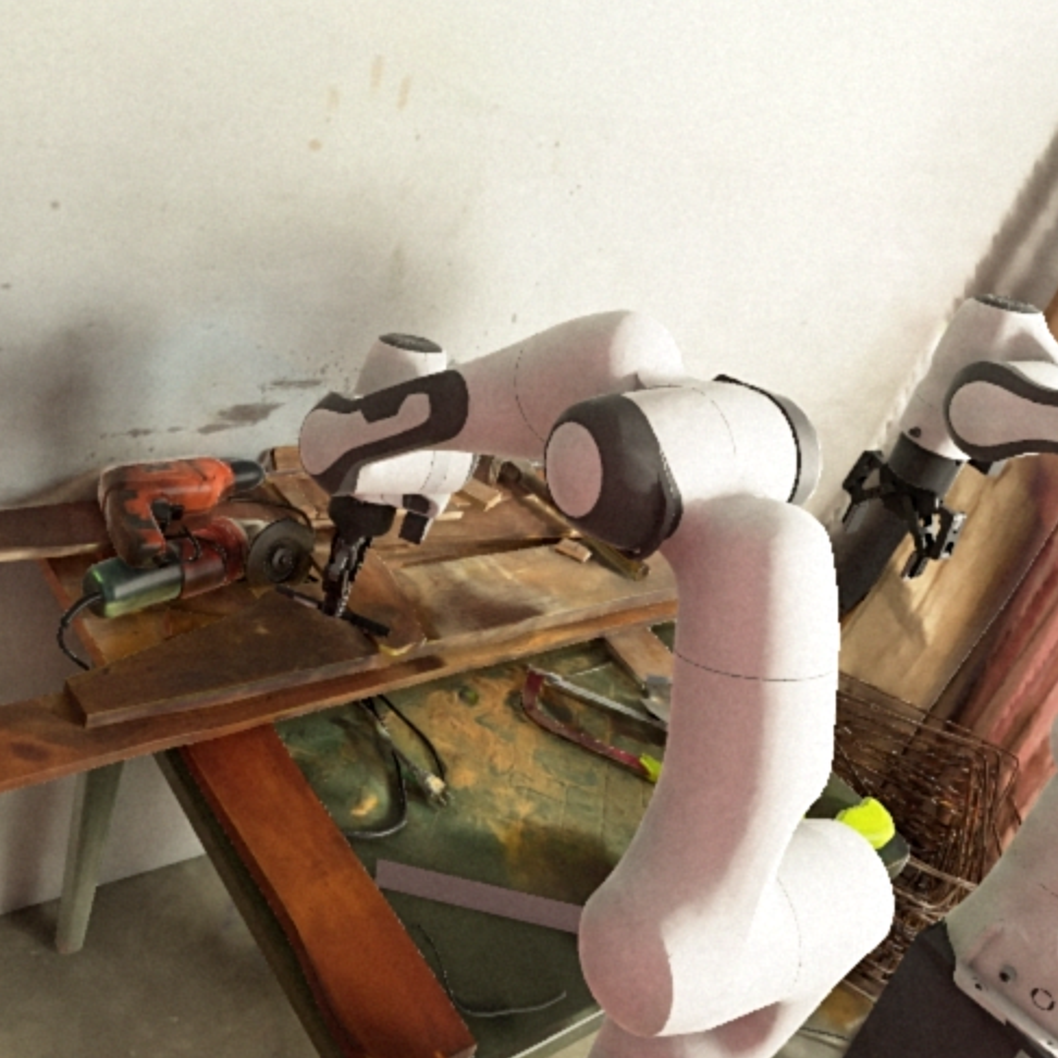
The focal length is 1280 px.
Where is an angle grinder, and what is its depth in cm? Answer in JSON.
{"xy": [277, 558], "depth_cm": 157.3}
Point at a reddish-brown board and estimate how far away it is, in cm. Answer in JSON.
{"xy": [360, 952], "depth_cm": 117.0}
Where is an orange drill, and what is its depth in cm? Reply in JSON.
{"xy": [138, 495], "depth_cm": 155.4}
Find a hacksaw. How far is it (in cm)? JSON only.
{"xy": [534, 691], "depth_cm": 160.4}
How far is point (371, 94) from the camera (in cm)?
154.0
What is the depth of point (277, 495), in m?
1.74
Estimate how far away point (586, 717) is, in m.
1.60
